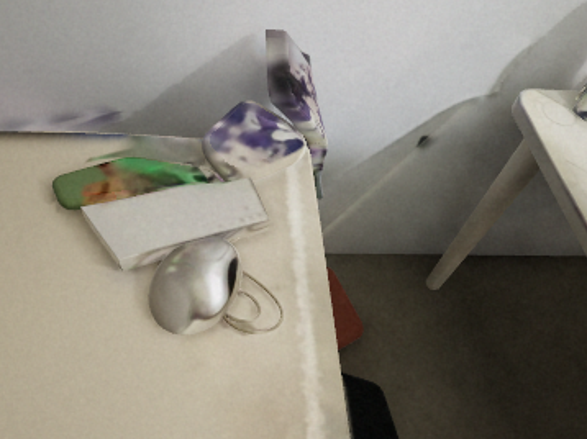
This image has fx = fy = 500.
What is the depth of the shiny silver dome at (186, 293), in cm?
66.1
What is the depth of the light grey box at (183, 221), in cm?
68.0
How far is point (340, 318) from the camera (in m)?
1.340
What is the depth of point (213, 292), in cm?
64.0
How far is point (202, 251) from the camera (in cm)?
66.7
